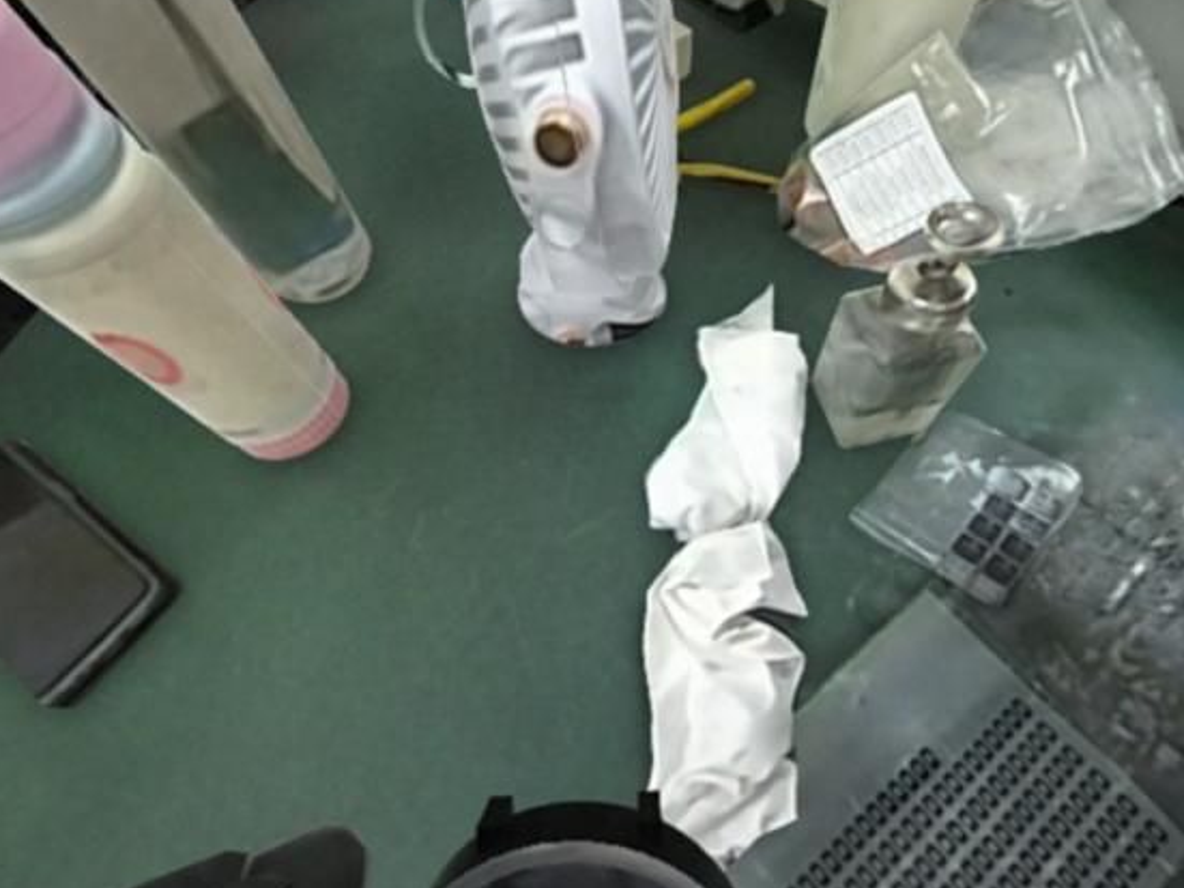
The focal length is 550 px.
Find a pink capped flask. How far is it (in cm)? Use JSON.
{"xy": [188, 314], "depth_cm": 22.0}
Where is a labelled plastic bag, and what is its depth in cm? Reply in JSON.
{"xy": [1094, 121], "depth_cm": 28.3}
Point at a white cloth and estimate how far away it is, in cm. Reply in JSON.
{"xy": [733, 605], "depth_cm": 24.4}
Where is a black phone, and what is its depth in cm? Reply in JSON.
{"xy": [48, 577], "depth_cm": 27.8}
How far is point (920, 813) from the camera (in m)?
0.223
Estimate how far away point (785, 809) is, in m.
0.215
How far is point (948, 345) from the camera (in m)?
0.231
